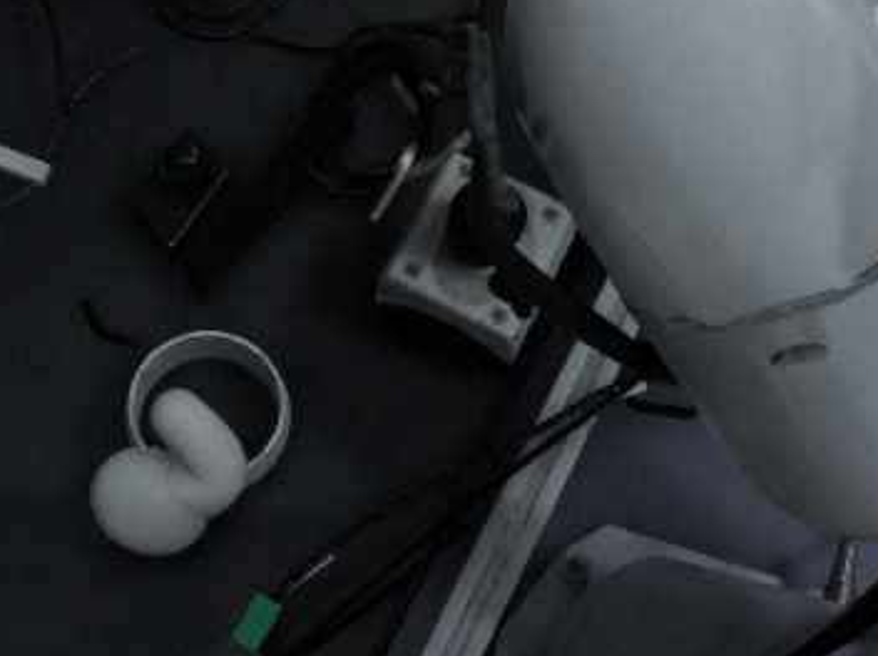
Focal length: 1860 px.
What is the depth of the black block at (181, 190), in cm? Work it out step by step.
True span ≈ 5.7 cm
Edges: (148, 235), (213, 149)
Apparent span = √((213 − 148)² + (235 − 149)²) = 108 px
Distance = focal length × true span ÷ apparent span = 1860 × 5.7 ÷ 108 = 98.2 cm
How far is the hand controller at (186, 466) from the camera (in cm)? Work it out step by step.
True span ≈ 11.6 cm
Edges: (151, 556), (238, 338)
Apparent span = √((238 − 151)² + (556 − 338)²) = 235 px
Distance = focal length × true span ÷ apparent span = 1860 × 11.6 ÷ 235 = 91.8 cm
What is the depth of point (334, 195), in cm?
95.6
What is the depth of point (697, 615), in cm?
78.7
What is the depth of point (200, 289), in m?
0.936
